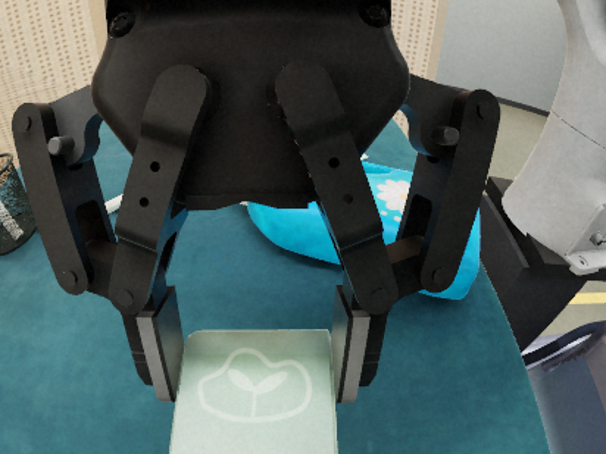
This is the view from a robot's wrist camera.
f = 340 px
Q: At what distance from the camera does the surface at <72, 419> appear? No need to be exact.
A: 18 centimeters
Q: At what distance from the camera does the surface at <108, 224> appear? No need to be exact.
A: 10 centimeters
Q: At what distance from the camera does the surface at <350, 322> appear? No need to be exact.
A: 9 centimeters
